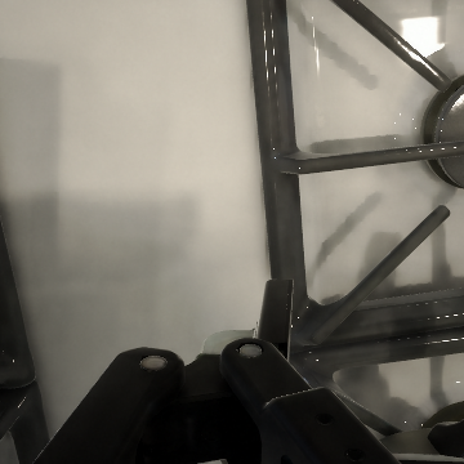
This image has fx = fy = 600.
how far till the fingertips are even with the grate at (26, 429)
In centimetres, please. 12.7
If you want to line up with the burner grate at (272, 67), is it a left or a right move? left
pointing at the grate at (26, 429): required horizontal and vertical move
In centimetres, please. 18.4 to the left, then 14.3 down
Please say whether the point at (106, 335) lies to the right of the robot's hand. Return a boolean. False
